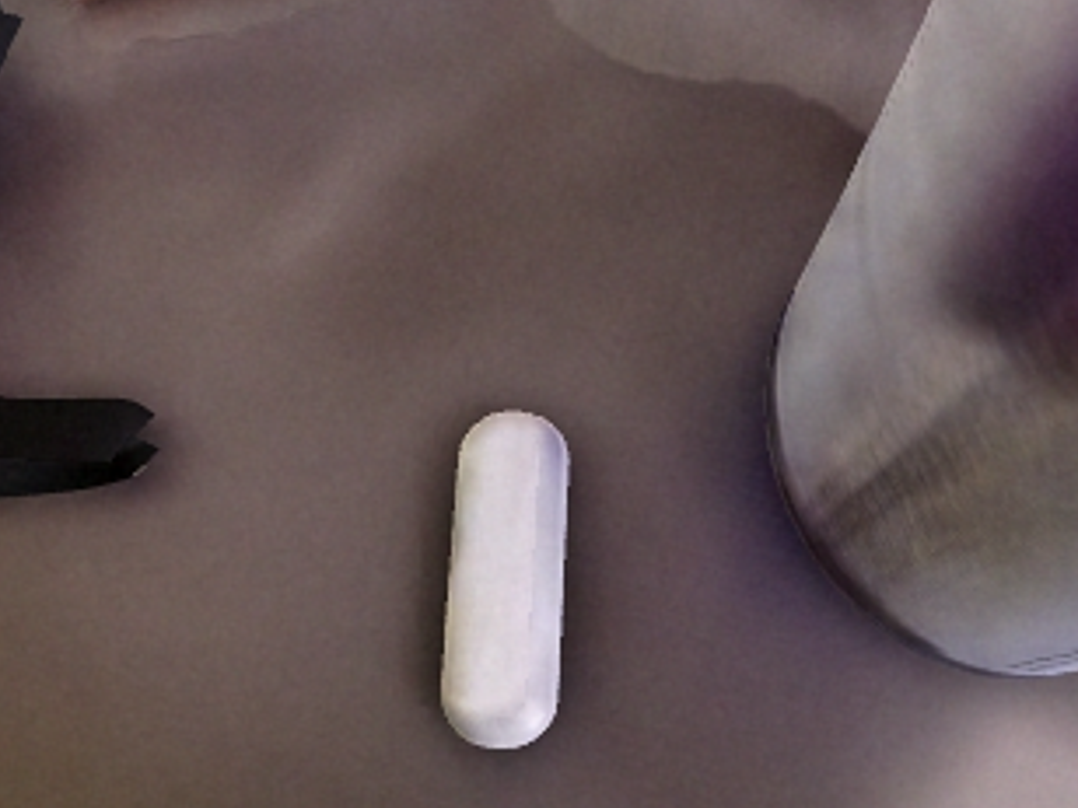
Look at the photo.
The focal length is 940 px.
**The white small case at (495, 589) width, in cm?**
about 2.3 centimetres

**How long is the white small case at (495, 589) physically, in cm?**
about 6.7 centimetres

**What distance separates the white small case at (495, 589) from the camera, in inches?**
about 7.0 inches

